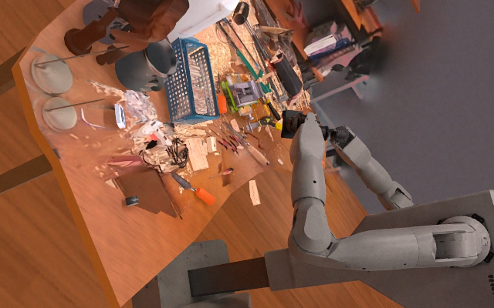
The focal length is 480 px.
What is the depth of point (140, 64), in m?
1.42
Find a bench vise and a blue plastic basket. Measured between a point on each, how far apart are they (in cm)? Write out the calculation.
Bench vise: at (235, 88), depth ≈ 184.2 cm
Blue plastic basket: at (190, 45), depth ≈ 168.9 cm
Difference in the image plane ≈ 19.9 cm
Depth difference = 184.2 - 168.9 = 15.3 cm
Straight-line distance = √(difference in the image plane² + depth difference²) = √(19.9² + 15.3²) = 25.1 cm
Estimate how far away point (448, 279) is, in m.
1.52
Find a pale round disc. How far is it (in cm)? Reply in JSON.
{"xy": [59, 107], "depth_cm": 125.6}
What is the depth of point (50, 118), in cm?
125.6
